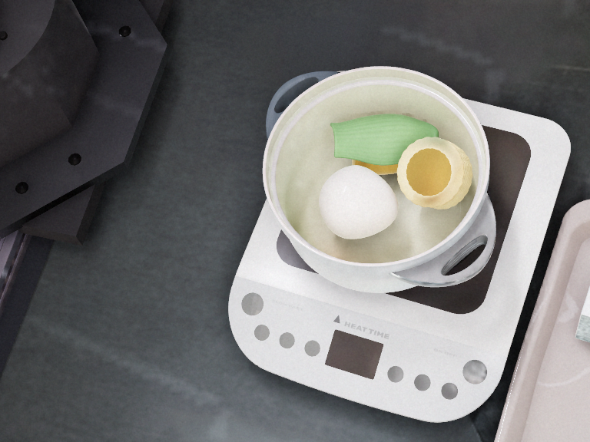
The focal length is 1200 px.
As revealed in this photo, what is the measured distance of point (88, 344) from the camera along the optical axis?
2.292 ft

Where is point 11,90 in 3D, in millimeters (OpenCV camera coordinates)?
(-159, -73, 670)

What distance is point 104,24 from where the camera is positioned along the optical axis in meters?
0.755

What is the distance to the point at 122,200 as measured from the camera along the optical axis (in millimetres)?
737

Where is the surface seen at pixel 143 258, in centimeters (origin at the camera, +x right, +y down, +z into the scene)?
(-9.1, 2.3, 71.8)

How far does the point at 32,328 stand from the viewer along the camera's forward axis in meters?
0.708

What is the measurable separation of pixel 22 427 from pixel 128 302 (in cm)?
9.4

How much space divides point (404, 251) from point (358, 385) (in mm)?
77

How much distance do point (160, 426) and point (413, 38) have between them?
0.947ft

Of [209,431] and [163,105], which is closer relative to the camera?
[209,431]

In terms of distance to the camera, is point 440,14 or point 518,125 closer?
point 518,125

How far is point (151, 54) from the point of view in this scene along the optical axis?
740 mm

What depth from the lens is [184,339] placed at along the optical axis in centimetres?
69.3

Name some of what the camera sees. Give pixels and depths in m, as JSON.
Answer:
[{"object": "husk leaf", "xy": [378, 139], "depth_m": 0.652}, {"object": "white toy egg", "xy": [352, 206], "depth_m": 0.627}, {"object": "pale yellow hollow cylinder", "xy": [436, 164], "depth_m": 0.626}]

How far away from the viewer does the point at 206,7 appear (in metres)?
0.791

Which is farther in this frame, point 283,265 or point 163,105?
point 163,105

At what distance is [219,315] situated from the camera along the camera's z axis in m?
0.696

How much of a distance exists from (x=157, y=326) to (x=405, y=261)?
0.571ft
